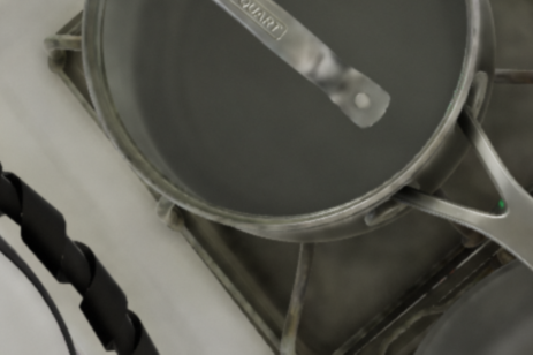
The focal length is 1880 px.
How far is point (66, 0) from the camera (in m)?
0.938
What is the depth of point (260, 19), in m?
0.741
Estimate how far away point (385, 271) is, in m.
0.898
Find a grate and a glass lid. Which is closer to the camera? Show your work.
Grate: pixel (531, 77), depth ≈ 84.4 cm
Glass lid: pixel (259, 37), depth ≈ 74.1 cm
Compare the depths: 74.1 < 84.4
Closer to the camera: glass lid
